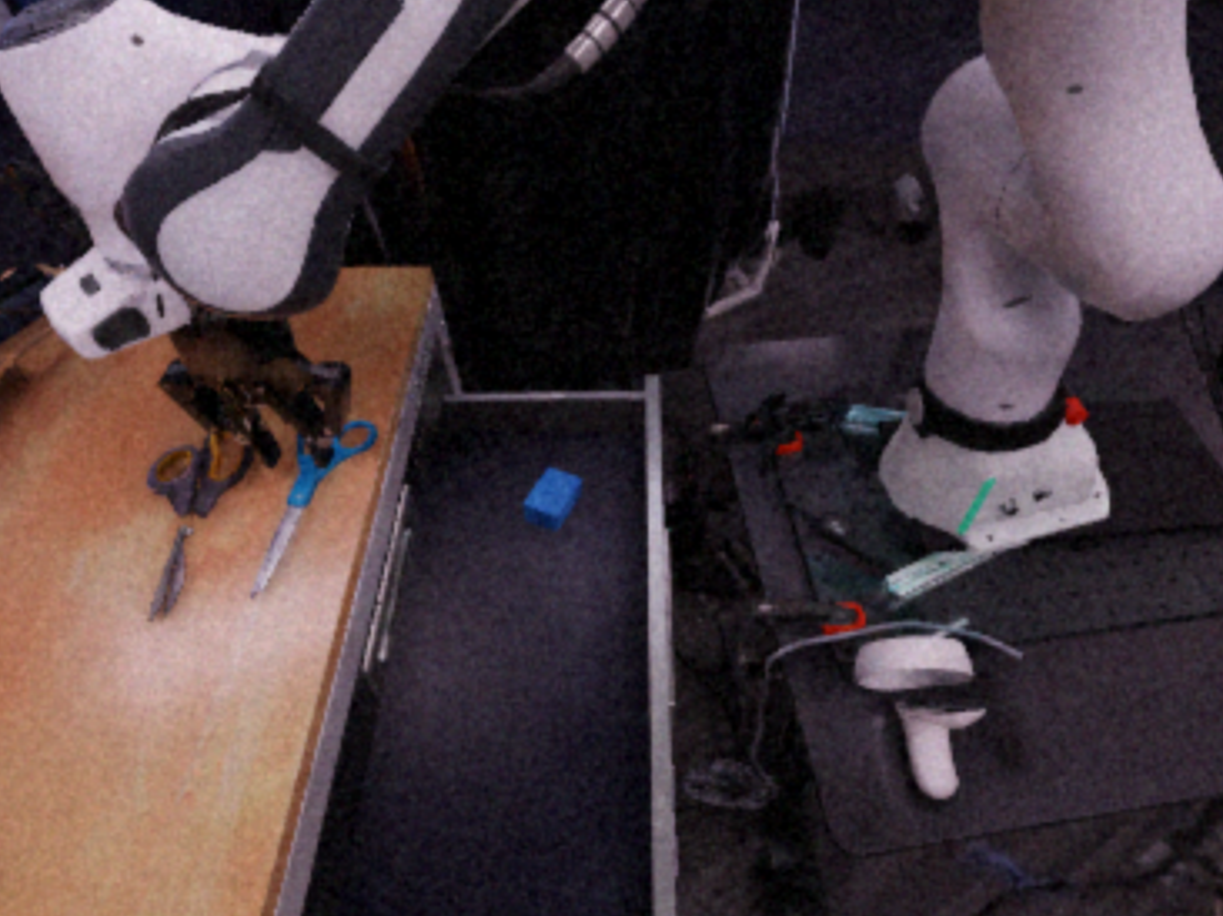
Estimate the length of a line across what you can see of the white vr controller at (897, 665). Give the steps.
Actual span ≈ 8.8 cm
Endpoints: (855, 665), (968, 665)
Apparent span = 968 - 855 = 113 px
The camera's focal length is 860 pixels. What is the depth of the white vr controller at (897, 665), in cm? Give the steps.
Distance = focal length · actual span / apparent span = 860 · 8.8 / 113 = 67.0 cm
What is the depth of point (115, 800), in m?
0.560
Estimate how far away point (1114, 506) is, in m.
0.839
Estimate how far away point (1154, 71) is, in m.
0.488
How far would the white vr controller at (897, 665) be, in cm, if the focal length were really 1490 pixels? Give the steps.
Distance = focal length · actual span / apparent span = 1490 · 8.8 / 113 = 116.0 cm
